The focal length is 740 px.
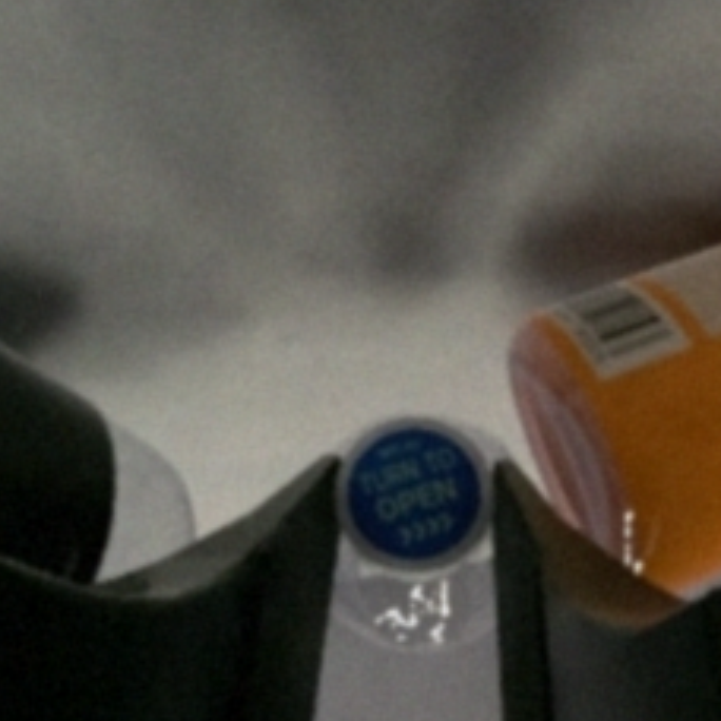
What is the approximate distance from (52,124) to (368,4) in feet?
0.15

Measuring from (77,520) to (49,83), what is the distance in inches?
2.91

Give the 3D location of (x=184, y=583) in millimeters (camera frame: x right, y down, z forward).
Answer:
(-19, 23, 76)

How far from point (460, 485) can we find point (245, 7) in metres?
0.09

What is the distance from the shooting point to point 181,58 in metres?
0.09

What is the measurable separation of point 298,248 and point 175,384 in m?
0.07

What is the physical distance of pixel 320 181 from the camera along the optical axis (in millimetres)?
119

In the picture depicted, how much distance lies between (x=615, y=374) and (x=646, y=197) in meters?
0.04

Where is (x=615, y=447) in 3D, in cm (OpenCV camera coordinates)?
(4.1, 1.3, 11.3)

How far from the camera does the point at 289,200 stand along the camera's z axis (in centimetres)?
12.3

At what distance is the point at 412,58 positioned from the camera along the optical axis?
3.68 inches

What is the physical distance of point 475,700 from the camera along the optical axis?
38.48 inches

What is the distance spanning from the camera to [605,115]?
108 millimetres

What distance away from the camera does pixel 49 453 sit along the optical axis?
0.398ft

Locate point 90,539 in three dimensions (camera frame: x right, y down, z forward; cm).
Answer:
(-5.0, 3.1, 12.5)

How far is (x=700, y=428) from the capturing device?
0.11m

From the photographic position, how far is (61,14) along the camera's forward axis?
7.6cm
